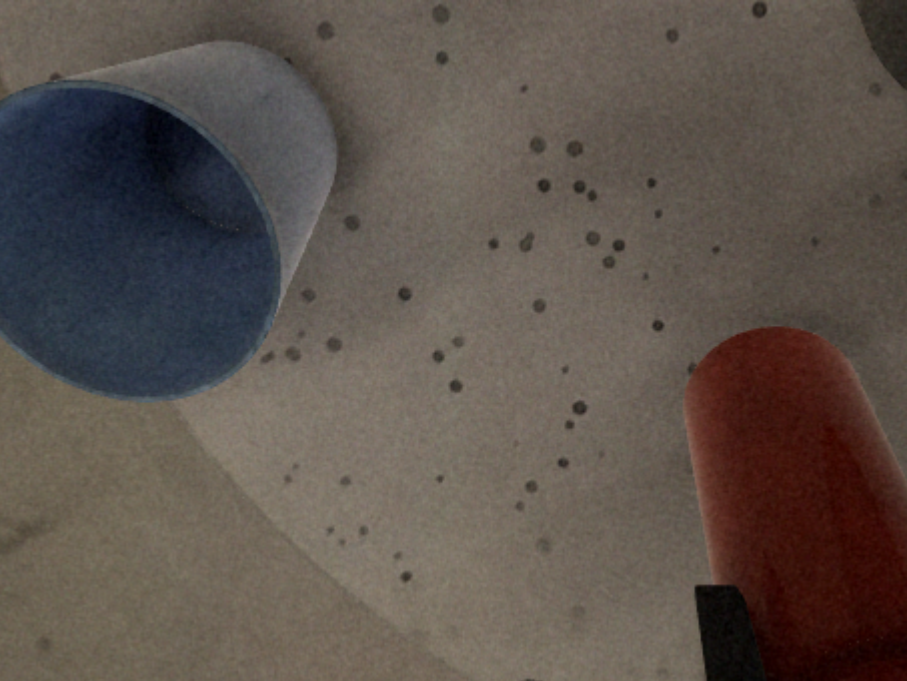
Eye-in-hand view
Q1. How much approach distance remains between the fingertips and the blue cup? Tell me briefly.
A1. About 67 mm along the axis.

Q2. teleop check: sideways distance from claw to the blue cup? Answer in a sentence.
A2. It's 126 mm left.

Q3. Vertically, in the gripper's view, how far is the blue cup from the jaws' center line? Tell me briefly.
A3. 57 mm up relative to the gripper axis.

